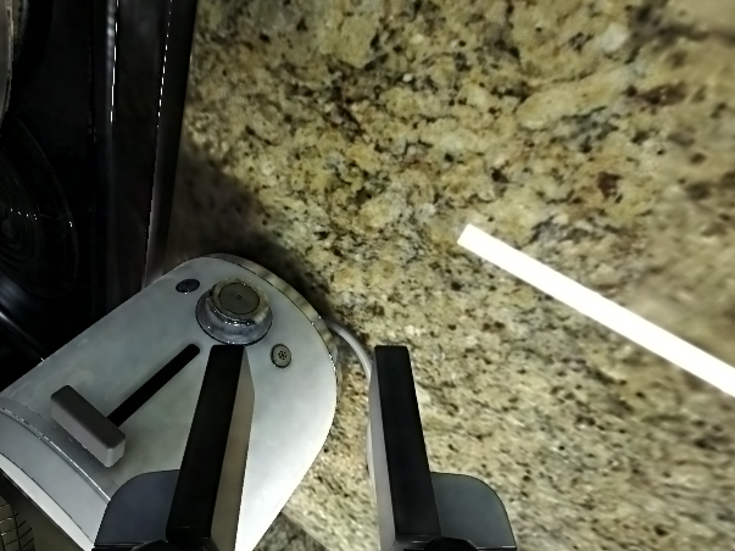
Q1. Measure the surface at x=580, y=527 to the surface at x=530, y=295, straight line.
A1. 18.1 cm

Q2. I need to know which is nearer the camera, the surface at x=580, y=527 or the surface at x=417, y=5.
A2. the surface at x=417, y=5

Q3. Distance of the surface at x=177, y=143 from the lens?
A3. 31.3 cm

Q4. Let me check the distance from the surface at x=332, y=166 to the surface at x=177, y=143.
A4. 13.3 cm

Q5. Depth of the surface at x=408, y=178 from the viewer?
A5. 25.8 cm

